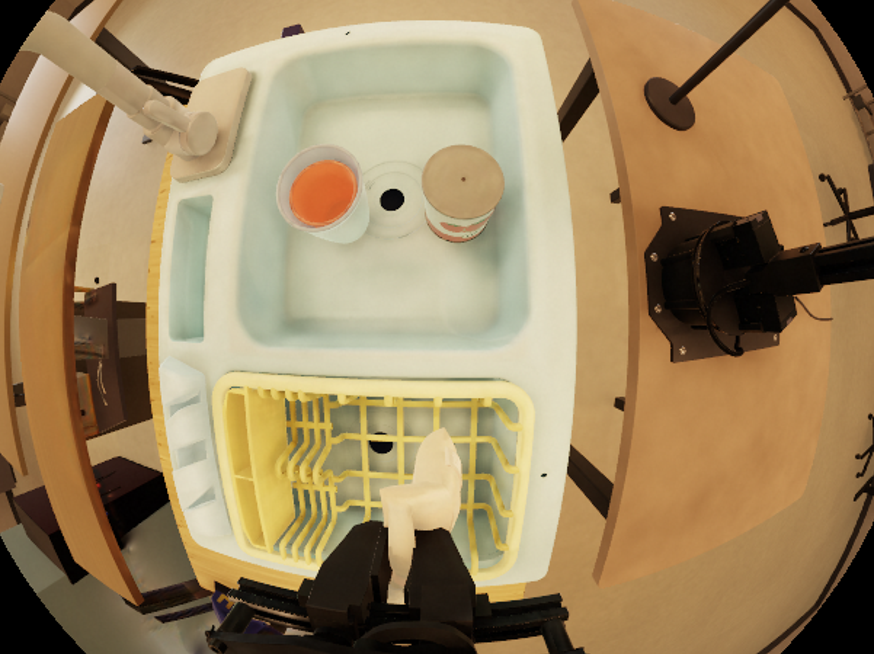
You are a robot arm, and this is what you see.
Should the hand be moved left or right to match up with the yellow dish rack seen at (259, 426)? left
Should the hand be moved left or right to match up with the cylindrical container? right
What's the approach distance from the fingertips to the cylindrical container? Give it in cm. Leave out the unit. 5.9
Along the line the hand is pointing, how far ahead of the fingertips does the yellow dish rack seen at (259, 426) lie? Give it in cm. Leave out the unit. 6.4
